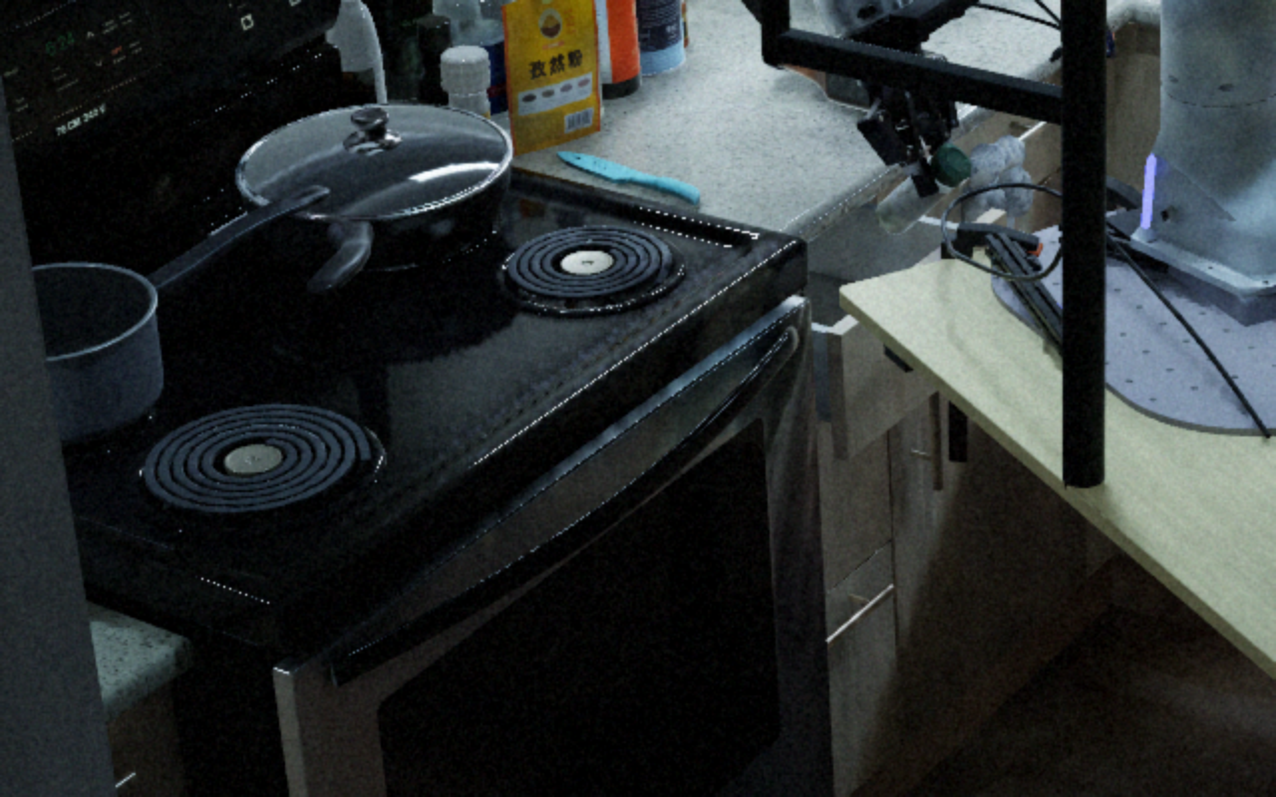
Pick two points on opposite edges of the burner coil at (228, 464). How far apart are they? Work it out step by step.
Actual size ~ 19.1 cm
Edges: (146, 464), (368, 464)
Apparent size = 368 - 146 = 222 px
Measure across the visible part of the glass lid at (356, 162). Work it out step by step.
Actual size ~ 26.5 cm
Edges: (237, 168), (512, 156)
Apparent size = sqrt((512 - 237)**2 + (168 - 156)**2) = 275 px
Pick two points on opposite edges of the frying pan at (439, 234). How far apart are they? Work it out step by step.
Actual size ~ 19.6 cm
Edges: (297, 259), (498, 212)
Apparent size = sqrt((498 - 297)**2 + (259 - 212)**2) = 206 px
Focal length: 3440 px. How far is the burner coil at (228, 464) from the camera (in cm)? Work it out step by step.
Depth = focal length * actual size / apparent size = 3440 * 19.1 / 222 = 296.0 cm
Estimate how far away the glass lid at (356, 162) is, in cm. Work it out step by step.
Depth = focal length * actual size / apparent size = 3440 * 26.5 / 275 = 331.5 cm
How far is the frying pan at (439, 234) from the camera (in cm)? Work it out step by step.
Depth = focal length * actual size / apparent size = 3440 * 19.6 / 206 = 327.3 cm
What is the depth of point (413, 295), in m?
3.223
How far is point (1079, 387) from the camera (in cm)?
276.8
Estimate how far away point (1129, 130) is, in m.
3.988
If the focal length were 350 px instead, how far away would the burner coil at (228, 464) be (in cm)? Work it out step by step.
Depth = focal length * actual size / apparent size = 350 * 19.1 / 222 = 30.1 cm
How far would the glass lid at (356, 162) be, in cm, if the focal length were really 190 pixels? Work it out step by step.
Depth = focal length * actual size / apparent size = 190 * 26.5 / 275 = 18.3 cm
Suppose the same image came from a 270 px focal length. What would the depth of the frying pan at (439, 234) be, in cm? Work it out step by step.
Depth = focal length * actual size / apparent size = 270 * 19.6 / 206 = 25.7 cm
